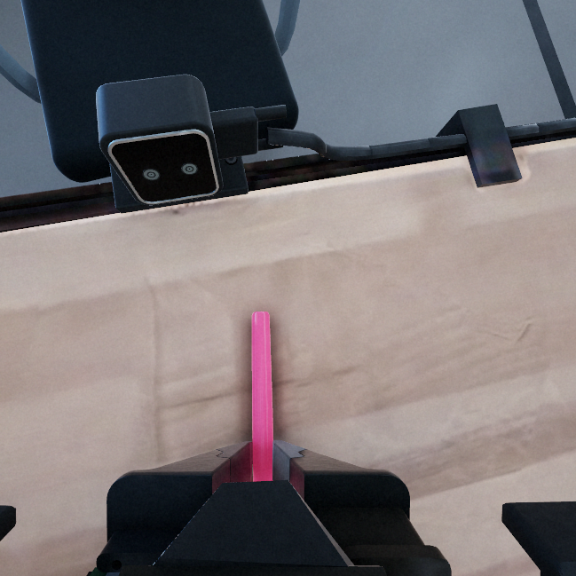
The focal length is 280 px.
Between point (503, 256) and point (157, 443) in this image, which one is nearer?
point (157, 443)

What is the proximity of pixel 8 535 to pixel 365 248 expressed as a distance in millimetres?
232

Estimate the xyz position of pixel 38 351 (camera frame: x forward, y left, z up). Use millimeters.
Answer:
(138, 130, -34)

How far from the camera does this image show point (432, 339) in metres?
0.166

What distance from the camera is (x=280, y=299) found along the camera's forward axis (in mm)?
160

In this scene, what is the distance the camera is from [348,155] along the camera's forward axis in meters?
0.176

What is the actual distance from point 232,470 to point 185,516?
2.3 cm

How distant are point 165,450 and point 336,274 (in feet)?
0.430

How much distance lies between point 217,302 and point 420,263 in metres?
0.120

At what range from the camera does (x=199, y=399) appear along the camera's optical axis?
0.470ft

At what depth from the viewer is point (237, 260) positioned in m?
0.161

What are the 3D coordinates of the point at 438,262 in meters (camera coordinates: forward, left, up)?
(0.176, -0.088, 0.014)

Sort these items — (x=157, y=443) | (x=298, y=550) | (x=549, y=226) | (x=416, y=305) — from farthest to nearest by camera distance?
(x=549, y=226)
(x=416, y=305)
(x=157, y=443)
(x=298, y=550)

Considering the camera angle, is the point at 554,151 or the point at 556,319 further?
the point at 554,151

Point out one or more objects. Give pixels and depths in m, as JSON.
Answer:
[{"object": "pink highlighter", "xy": [262, 352], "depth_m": 0.142}]

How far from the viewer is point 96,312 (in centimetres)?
14.6

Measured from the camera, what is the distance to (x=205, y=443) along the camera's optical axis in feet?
0.457

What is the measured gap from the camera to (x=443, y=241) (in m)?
0.179
